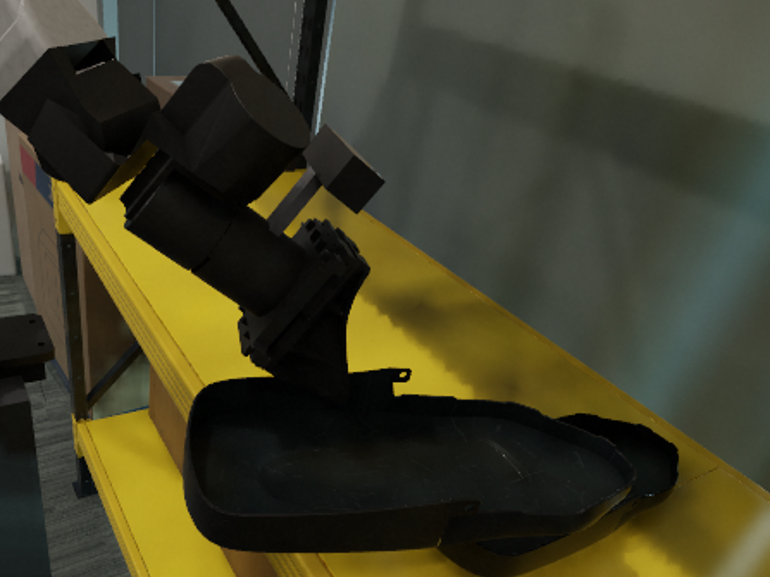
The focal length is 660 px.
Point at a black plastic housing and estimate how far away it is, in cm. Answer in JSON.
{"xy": [376, 471], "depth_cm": 47.2}
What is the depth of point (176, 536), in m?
1.208
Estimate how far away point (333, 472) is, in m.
0.465
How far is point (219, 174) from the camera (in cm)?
36.5
